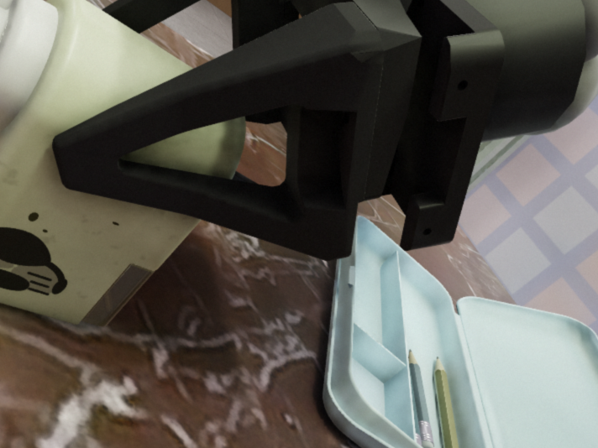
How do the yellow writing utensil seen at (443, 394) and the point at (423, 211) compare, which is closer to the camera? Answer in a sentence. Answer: Comparing the yellow writing utensil seen at (443, 394) with the point at (423, 211), the nearer to the camera is the point at (423, 211).
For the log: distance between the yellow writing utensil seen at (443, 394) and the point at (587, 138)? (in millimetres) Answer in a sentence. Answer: In the real scene, the yellow writing utensil seen at (443, 394) and the point at (587, 138) are separated by 486 millimetres, point to point.
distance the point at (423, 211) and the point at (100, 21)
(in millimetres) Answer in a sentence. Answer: As the crow flies, the point at (423, 211) to the point at (100, 21) is 96 millimetres.
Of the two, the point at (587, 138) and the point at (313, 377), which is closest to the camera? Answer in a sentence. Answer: Of the point at (587, 138) and the point at (313, 377), the lower depth value goes to the point at (313, 377).
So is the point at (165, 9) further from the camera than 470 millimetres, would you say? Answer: nope
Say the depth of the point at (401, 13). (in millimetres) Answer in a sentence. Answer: Looking through the camera, the point at (401, 13) is about 161 millimetres away.
